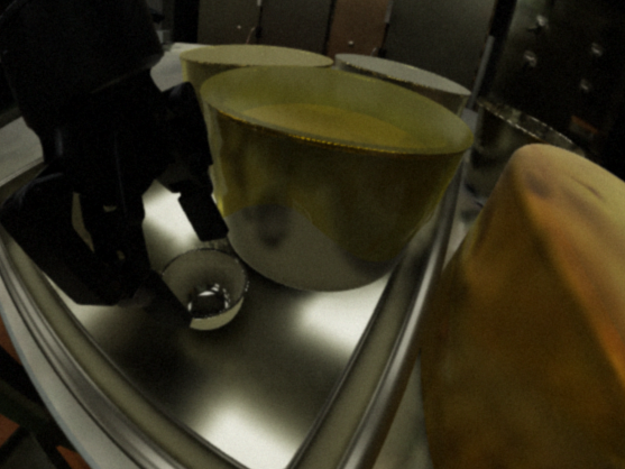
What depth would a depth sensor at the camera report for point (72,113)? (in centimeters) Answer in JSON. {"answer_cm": 8.9}
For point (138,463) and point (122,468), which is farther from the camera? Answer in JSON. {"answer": "point (122,468)"}
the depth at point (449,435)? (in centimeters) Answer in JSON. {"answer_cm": 13.0}
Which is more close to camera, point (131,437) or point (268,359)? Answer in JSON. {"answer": "point (131,437)"}
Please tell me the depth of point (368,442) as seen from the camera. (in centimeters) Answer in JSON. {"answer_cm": 10.6}
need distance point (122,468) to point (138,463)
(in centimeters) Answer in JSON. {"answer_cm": 6.2}
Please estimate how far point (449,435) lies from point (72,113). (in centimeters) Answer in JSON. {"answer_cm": 23.3}
